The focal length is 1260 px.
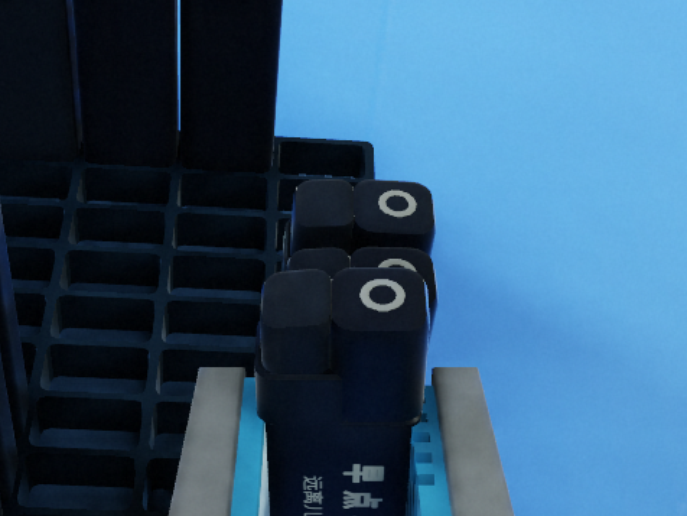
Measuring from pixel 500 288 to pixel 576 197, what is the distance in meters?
0.037

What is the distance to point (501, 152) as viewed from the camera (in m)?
0.305

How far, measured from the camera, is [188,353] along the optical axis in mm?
238

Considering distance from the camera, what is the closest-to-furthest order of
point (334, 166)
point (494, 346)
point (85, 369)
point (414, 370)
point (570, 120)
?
1. point (414, 370)
2. point (85, 369)
3. point (494, 346)
4. point (334, 166)
5. point (570, 120)

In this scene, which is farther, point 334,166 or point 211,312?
point 334,166

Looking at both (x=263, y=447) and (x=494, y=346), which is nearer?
(x=263, y=447)

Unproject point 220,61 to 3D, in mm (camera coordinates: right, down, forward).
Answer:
(-25, -39, 252)

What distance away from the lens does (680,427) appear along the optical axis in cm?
25.2

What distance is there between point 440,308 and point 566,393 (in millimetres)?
32

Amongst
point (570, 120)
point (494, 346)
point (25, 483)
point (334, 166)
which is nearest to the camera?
point (25, 483)

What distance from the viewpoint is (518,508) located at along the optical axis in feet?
0.771

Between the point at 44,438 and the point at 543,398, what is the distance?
0.098m

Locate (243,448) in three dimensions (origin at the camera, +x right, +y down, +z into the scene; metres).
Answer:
(-0.012, 0.022, 0.146)

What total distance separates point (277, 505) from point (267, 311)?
0.106 feet

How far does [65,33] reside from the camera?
0.248m

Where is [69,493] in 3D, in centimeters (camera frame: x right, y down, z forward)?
(-4.9, 4.2, 22.5)

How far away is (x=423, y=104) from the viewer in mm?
315

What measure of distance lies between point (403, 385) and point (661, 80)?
8.25 inches

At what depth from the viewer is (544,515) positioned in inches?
9.23

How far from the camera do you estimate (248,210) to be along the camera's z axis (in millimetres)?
279

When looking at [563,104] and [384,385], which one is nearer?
[384,385]

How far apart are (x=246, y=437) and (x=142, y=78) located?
0.125m

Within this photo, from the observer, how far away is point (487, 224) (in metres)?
0.287
